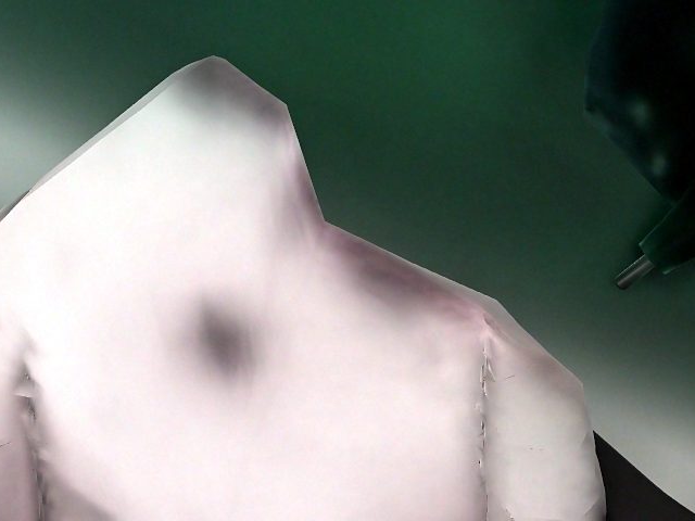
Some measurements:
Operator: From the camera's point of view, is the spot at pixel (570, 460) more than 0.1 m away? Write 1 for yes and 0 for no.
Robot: 0
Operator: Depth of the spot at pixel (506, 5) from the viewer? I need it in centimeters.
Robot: about 19.8 cm
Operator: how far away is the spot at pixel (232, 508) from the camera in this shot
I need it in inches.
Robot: about 4.0 in
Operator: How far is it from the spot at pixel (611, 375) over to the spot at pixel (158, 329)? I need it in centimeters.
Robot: about 12.9 cm
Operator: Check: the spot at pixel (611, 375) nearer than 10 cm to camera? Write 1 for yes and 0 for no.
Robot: 0
